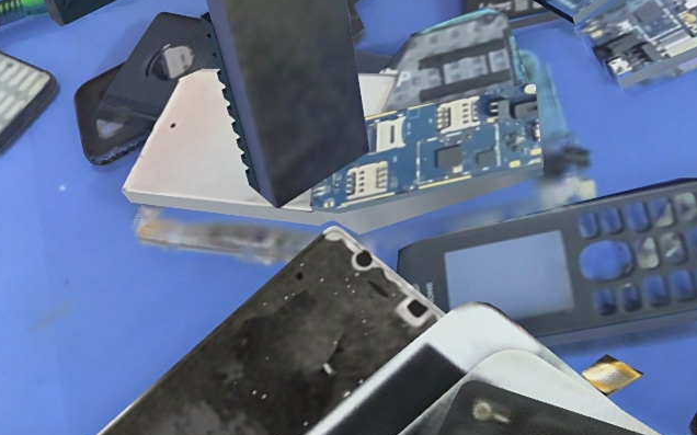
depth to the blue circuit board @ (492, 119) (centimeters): 32.2
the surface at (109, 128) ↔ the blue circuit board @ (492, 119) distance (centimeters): 16.6
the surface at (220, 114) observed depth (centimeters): 37.0
